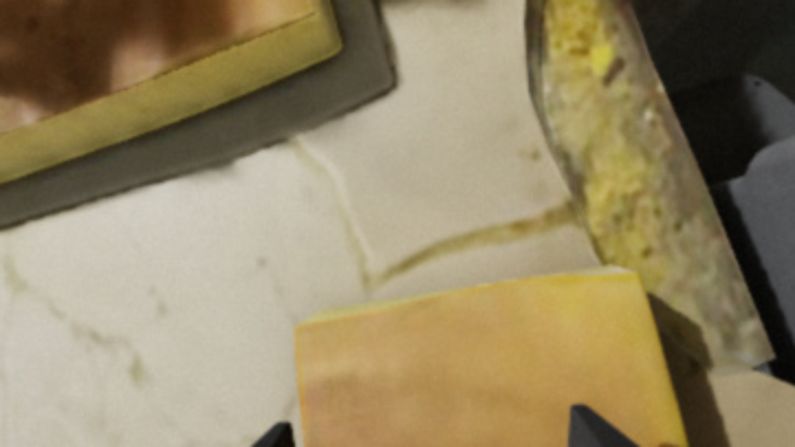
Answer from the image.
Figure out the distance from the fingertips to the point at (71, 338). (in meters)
0.167 m
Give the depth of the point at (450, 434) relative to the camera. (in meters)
0.138 m
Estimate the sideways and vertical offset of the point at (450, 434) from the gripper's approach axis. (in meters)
right: 0.007 m / down: 0.025 m
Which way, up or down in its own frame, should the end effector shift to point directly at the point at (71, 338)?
down
